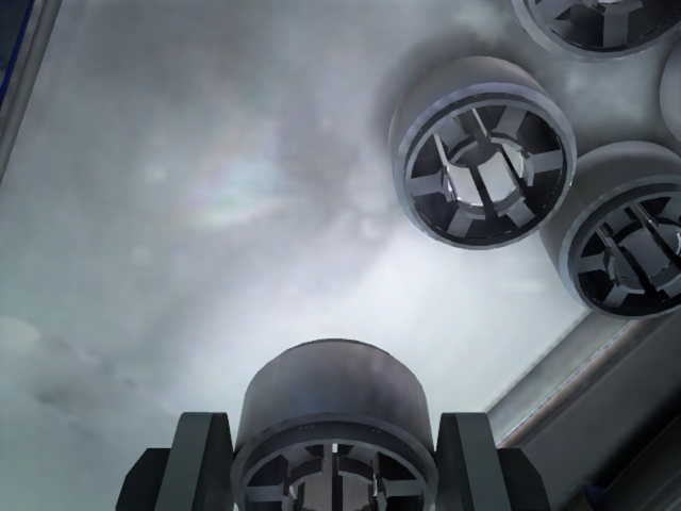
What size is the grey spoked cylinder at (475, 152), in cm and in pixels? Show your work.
Real size ~ 3.9 cm
Opposite edges: (416, 82), (538, 228)
Size in pixels = sqrt((538 - 416)**2 + (228 - 82)**2) = 190 px
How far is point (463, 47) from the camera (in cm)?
13.1
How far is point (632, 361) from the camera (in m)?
0.159
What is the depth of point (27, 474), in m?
0.206
